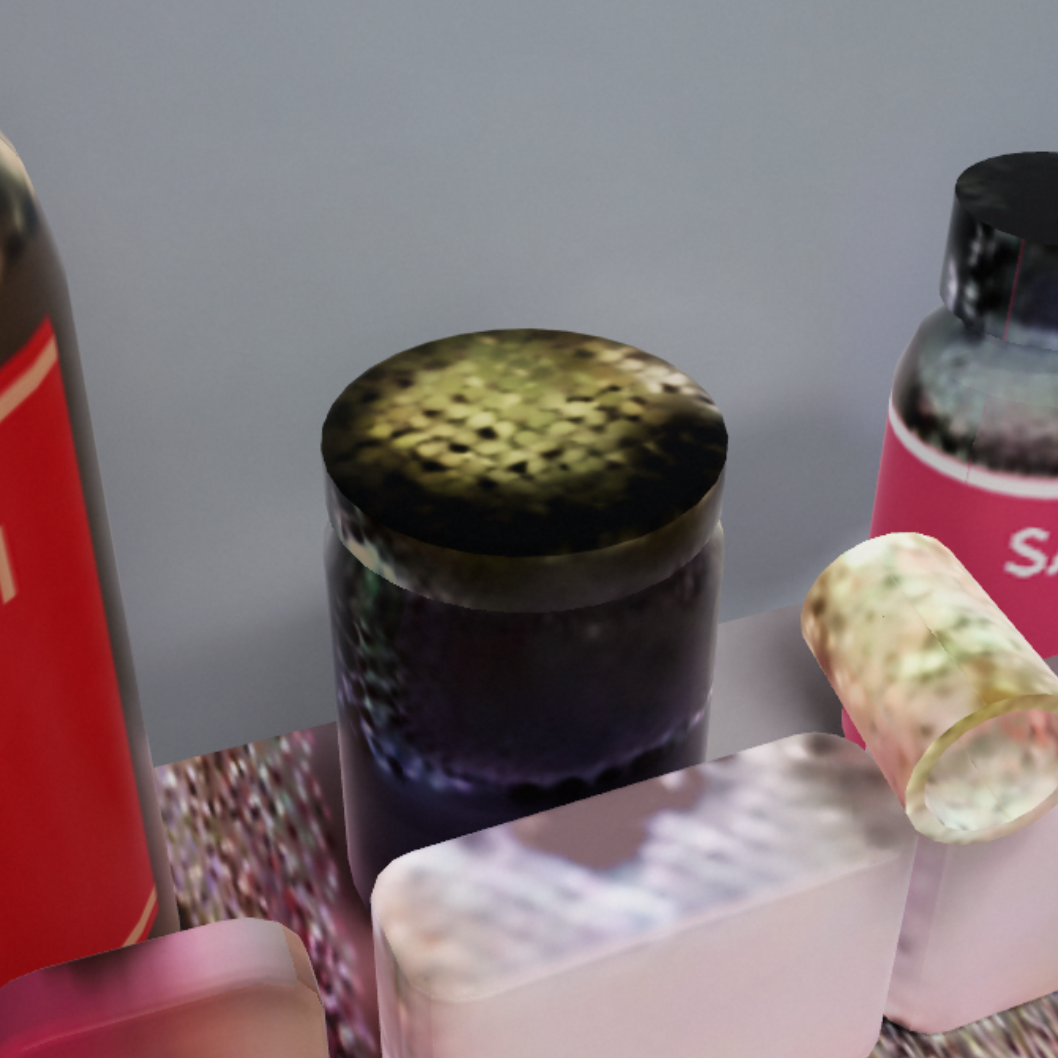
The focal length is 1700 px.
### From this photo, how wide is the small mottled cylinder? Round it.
~3 cm.

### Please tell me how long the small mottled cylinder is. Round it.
~5 cm.

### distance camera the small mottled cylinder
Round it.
~26 cm.

